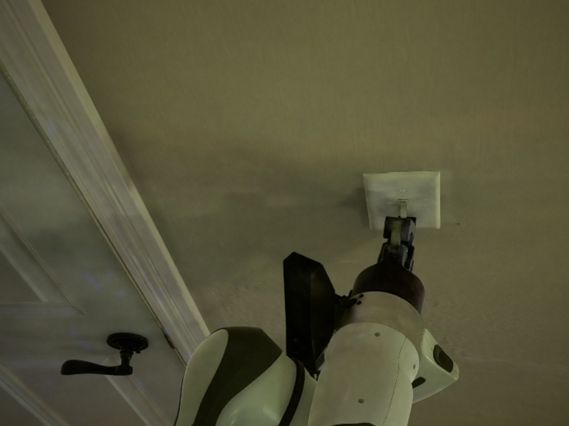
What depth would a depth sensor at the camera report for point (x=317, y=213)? Roughly 1144mm
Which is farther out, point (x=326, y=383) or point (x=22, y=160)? Point (x=22, y=160)
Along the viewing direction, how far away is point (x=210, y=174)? Roughly 1079mm
